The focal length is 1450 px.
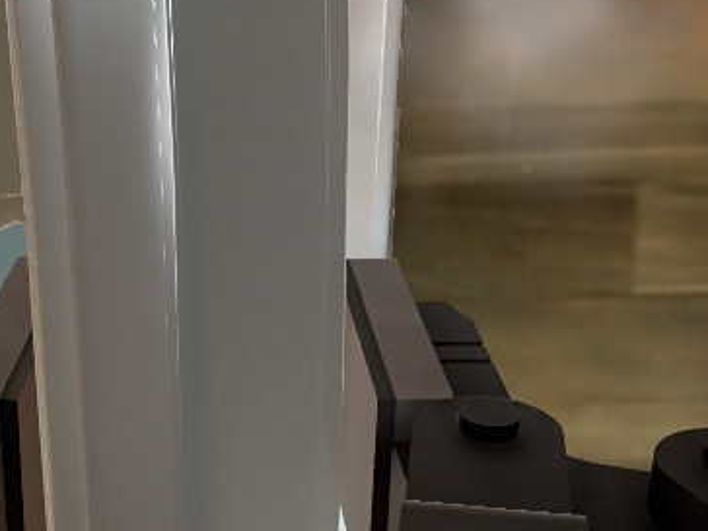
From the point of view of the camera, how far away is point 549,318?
487 mm

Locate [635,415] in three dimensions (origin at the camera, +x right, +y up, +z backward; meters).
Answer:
(0.096, -0.051, -0.500)

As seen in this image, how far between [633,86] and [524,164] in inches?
1.60

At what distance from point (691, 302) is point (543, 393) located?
5.7 cm

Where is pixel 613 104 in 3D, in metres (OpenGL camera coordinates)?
(0.080, 0.050, -0.460)

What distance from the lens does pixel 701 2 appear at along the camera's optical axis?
0.449 m

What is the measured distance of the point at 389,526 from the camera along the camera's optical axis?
4.97 inches

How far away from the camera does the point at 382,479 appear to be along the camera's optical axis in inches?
4.95

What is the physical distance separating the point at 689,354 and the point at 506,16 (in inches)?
5.18

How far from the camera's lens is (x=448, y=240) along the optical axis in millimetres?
476

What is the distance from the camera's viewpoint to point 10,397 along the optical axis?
0.394ft

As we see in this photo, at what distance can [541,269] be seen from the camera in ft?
1.575

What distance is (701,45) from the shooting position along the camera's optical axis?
0.454 m

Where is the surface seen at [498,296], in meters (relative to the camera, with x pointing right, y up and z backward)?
(0.048, -0.010, -0.484)

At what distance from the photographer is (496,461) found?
11.2cm
